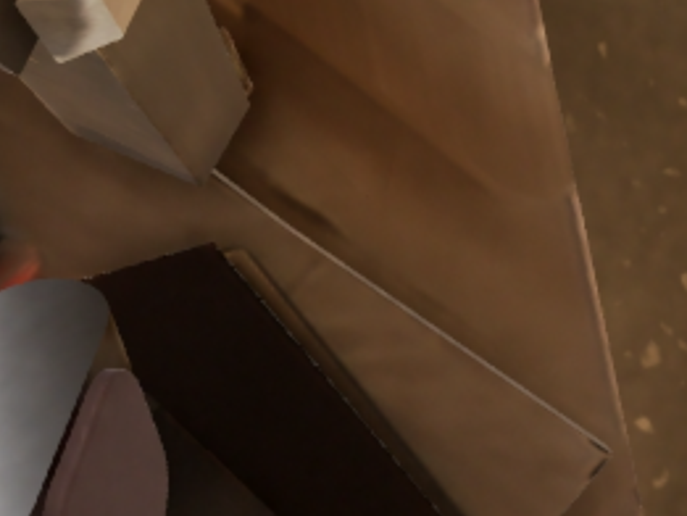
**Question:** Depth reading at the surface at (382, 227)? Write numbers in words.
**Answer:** Three hundred twenty-six millimetres

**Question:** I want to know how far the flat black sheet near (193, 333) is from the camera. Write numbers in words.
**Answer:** Three hundred seven millimetres

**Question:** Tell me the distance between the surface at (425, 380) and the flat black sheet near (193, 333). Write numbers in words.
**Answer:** Seventy-eight millimetres

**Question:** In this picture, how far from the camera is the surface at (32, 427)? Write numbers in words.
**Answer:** One hundred twelve millimetres

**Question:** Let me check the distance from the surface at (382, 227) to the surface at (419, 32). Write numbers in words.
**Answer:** Seventy millimetres

